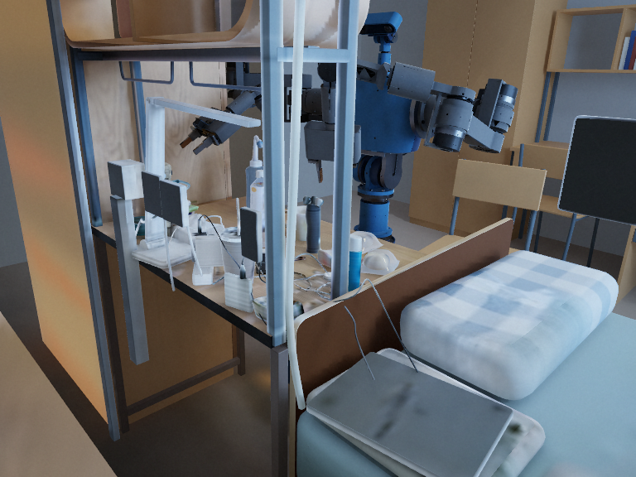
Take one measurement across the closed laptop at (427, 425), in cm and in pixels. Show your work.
Actual size ≈ 28.6 cm
Endpoints: (329, 385), (492, 452)
Size in the image = √((492 − 329)² + (452 − 385)²) = 176 px
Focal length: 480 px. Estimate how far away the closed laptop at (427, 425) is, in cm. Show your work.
Depth = focal length × actual size / size in the image = 480 × 28.6 / 176 = 78.0 cm
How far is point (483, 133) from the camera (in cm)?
120.1
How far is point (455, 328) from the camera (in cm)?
95.3
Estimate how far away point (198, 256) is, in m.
1.070
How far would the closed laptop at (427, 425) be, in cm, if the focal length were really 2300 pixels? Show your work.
Depth = focal length × actual size / size in the image = 2300 × 28.6 / 176 = 373.8 cm
